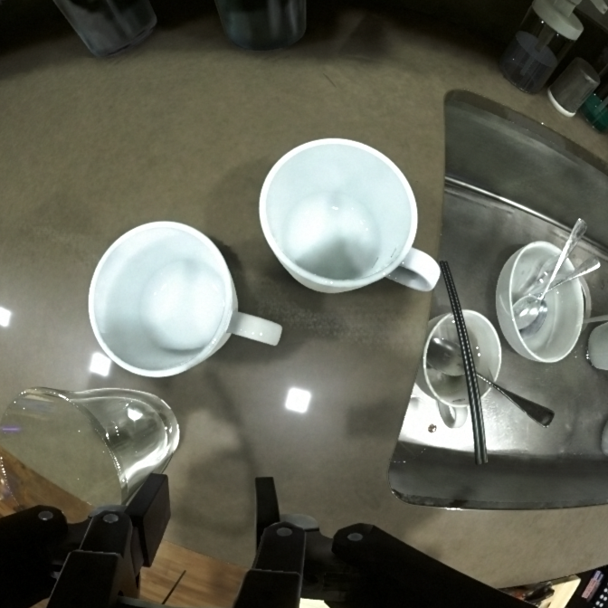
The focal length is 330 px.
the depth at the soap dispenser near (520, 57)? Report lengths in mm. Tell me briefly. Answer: From the lens, the soap dispenser near (520, 57) is about 243 mm away.
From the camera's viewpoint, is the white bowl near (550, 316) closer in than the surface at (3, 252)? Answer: No
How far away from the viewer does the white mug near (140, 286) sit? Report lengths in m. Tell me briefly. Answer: The estimated depth of the white mug near (140, 286) from the camera is 0.218 m.
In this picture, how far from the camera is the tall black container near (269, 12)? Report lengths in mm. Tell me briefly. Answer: The estimated depth of the tall black container near (269, 12) from the camera is 221 mm.
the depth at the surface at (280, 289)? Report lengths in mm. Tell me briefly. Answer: Relative to the camera, the surface at (280, 289) sits at a depth of 244 mm.
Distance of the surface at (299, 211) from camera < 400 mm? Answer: Yes
